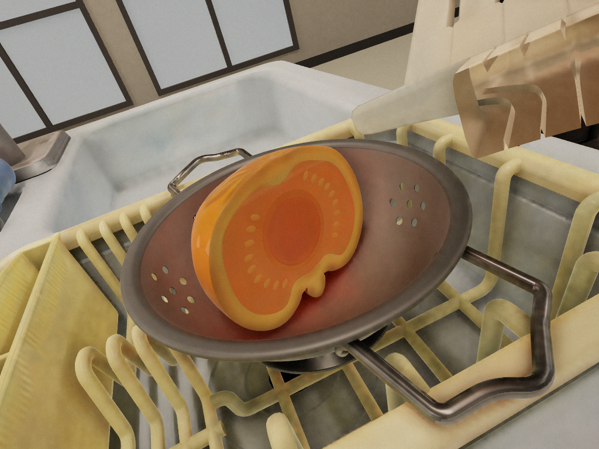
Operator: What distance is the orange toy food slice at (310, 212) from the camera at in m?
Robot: 0.113 m
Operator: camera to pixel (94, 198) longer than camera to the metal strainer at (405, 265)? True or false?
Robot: true
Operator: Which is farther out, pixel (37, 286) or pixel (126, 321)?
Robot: pixel (126, 321)
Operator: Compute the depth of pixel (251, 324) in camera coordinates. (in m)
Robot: 0.102 m
